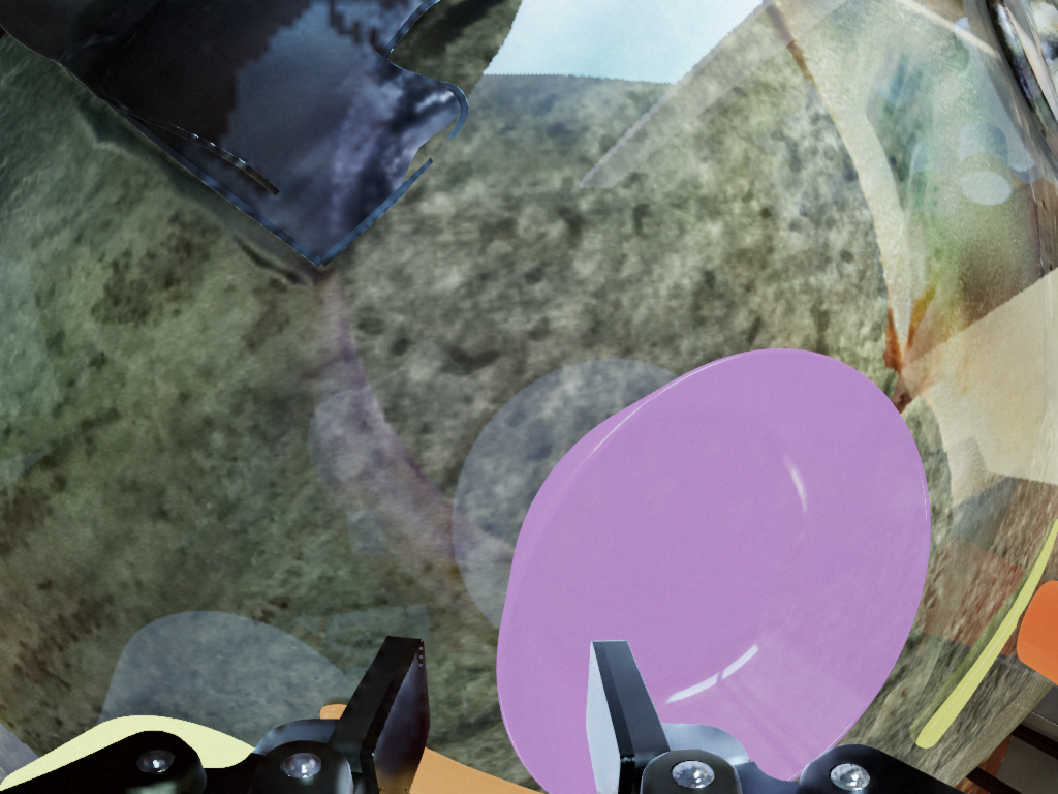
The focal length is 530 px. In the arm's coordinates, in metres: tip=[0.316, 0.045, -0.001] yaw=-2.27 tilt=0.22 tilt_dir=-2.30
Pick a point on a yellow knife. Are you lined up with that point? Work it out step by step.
Yellow knife: pixel (995, 644)
Where the gripper would land: (503, 668)
Offset right in the image ~ 0.285 m
Offset up in the image ~ -0.088 m (as if seen from straight overhead; perspective puts the point's pixel above the landing spot)
Image right, in the arm's axes = (cos(yaw), sin(yaw)) = (cos(-2.27), sin(-2.27)) = (-0.644, -0.765)
Image up, in the arm's axes = (-sin(yaw), cos(yaw)) = (0.765, -0.644)
Move = offset right * image right + offset up * image up = 0.285 * (-0.644, -0.765) + (-0.088) * (0.765, -0.644) = (-0.251, -0.161) m
Goal = tip + move = (0.316, 0.045) + (-0.251, -0.161) = (0.065, -0.116) m
Length of the move = sqrt((-0.251)**2 + (-0.161)**2) = 0.298 m
Lined up (within 0.02 m)? 0.298 >= 0.02, so no
